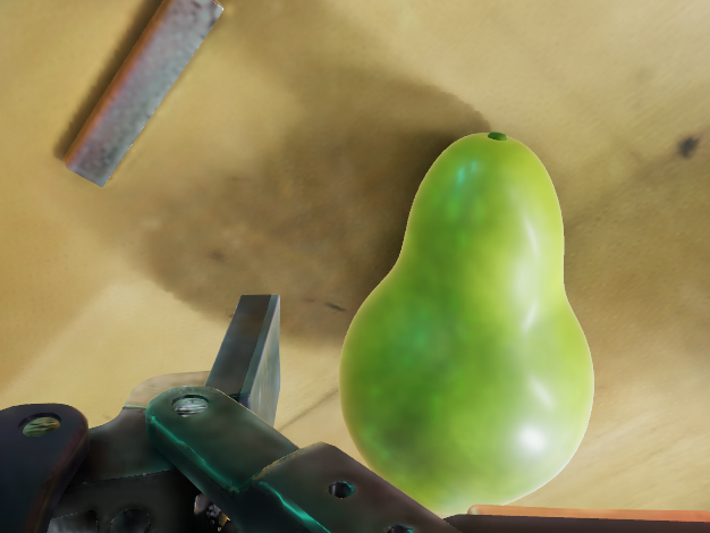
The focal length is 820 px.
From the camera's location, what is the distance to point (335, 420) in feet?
0.883

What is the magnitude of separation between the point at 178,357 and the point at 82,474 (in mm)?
148

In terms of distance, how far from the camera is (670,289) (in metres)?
0.229

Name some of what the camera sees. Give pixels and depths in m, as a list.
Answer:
- small flat strip (149, 85): 0.186 m
- green avocado (442, 378): 0.179 m

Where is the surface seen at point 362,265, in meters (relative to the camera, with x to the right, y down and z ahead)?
(0.002, 0.000, 0.225)

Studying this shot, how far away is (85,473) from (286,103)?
11.0 cm

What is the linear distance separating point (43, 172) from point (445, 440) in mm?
119

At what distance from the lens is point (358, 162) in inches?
7.97

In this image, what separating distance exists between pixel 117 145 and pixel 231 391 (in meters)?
0.100

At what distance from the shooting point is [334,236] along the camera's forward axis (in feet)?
0.716

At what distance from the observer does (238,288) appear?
23.1 centimetres

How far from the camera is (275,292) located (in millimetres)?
232

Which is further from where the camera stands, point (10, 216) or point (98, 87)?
point (10, 216)

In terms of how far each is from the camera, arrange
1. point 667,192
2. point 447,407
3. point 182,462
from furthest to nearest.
point 667,192, point 447,407, point 182,462

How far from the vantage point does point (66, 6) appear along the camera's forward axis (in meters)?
0.177

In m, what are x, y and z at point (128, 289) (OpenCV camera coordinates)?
(-0.064, 0.007, 0.232)

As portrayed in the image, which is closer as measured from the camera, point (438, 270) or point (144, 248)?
point (438, 270)

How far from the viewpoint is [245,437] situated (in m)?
0.102
